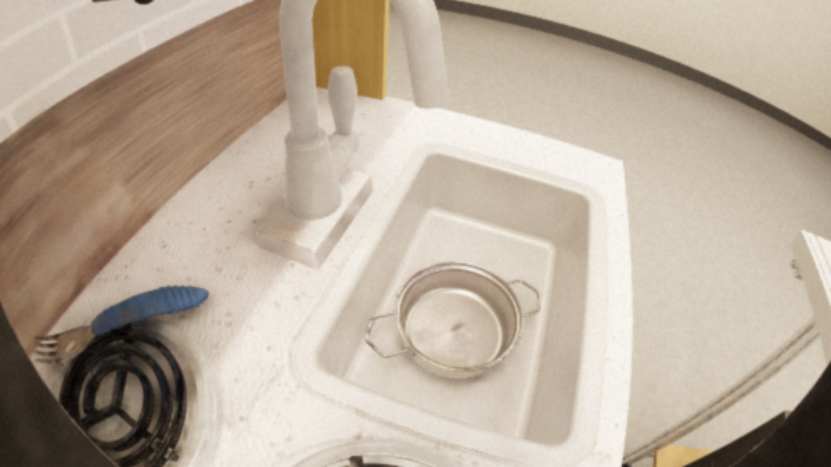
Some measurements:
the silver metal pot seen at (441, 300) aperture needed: 0.098 m
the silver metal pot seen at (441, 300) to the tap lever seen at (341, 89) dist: 0.189 m
